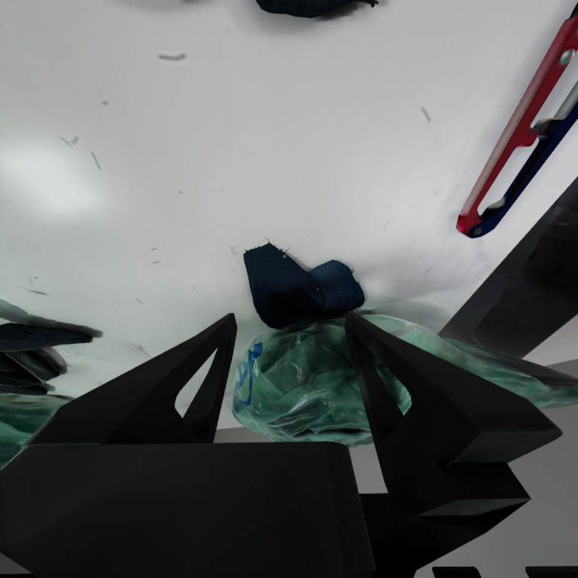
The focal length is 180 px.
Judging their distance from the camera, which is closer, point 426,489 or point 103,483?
point 103,483

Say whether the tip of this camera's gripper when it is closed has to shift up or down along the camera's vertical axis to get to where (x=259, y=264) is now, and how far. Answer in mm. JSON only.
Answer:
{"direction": "up", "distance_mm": 36}

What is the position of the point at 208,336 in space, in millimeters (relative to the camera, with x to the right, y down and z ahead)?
(-36, 22, 80)

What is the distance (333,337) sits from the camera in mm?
132

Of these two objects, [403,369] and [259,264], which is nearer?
[403,369]

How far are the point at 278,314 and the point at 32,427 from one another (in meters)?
0.285

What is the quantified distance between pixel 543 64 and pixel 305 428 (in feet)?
0.769

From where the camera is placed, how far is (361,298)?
0.467 feet

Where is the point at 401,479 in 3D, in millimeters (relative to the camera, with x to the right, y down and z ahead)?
(41, 70, 65)

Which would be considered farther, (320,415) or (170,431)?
(320,415)

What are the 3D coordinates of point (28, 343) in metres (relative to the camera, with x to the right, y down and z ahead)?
(-0.191, 0.040, 0.130)

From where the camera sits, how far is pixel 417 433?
56 mm

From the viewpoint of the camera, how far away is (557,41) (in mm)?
66

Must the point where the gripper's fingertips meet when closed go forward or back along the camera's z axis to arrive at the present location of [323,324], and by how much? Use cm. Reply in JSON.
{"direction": "forward", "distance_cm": 2.5}

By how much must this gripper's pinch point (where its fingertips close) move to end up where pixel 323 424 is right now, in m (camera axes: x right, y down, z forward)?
(0.027, 0.088, 0.023)

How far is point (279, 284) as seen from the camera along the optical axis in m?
0.126

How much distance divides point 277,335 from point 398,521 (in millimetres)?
106

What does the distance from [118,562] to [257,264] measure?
106mm

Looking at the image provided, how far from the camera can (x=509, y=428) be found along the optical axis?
0.038 meters

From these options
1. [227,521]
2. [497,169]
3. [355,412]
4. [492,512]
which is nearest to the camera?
[227,521]

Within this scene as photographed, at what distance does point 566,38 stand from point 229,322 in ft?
0.585

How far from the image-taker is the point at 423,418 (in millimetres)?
53

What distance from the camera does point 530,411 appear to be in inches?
1.59

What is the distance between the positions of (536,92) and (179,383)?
0.177 m

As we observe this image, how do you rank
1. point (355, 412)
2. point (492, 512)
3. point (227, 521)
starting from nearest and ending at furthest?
point (227, 521), point (492, 512), point (355, 412)

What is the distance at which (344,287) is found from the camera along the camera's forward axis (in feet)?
0.438

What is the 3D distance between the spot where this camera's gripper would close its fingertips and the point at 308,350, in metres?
0.037
